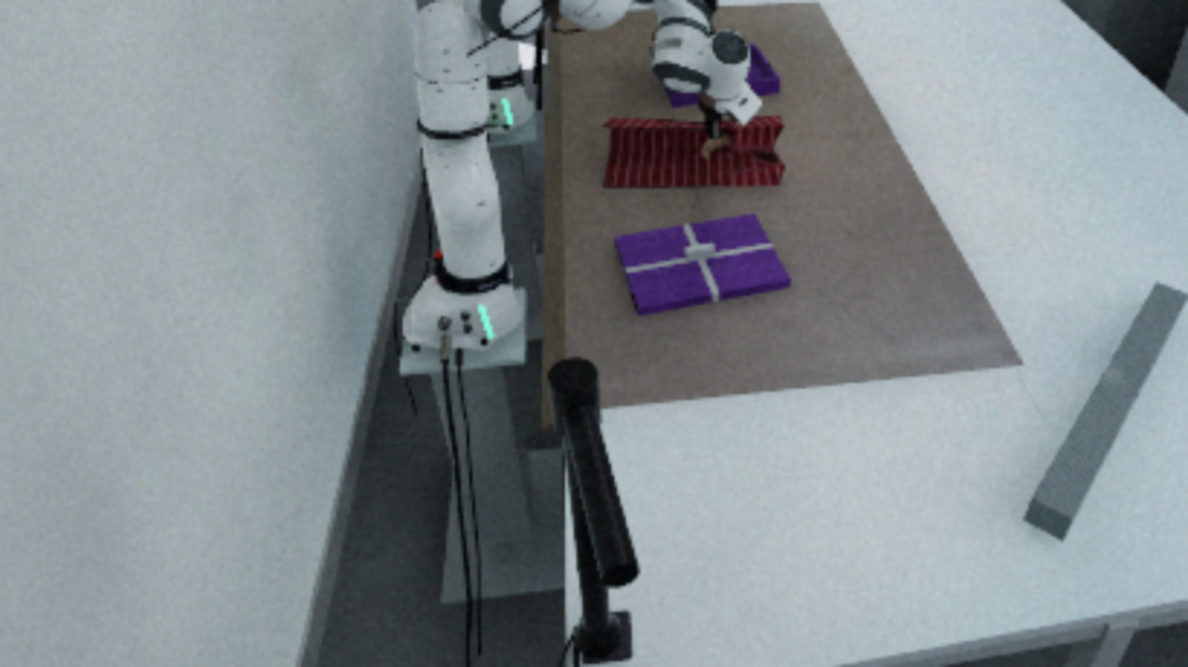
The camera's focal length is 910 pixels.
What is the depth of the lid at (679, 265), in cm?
179.6
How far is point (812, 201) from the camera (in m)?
1.969
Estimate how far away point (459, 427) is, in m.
1.860
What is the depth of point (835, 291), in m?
1.732
